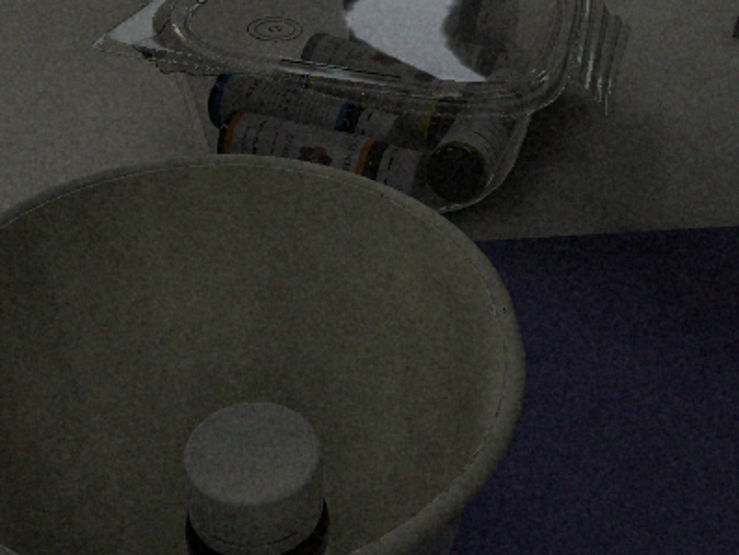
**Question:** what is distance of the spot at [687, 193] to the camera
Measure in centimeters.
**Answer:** 37

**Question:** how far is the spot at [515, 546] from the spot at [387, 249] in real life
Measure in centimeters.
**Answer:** 11

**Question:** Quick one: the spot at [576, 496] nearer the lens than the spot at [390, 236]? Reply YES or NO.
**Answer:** NO

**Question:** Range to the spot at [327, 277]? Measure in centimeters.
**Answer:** 17

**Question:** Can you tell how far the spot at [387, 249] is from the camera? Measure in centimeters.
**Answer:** 16

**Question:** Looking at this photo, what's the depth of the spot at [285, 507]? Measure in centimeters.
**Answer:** 13

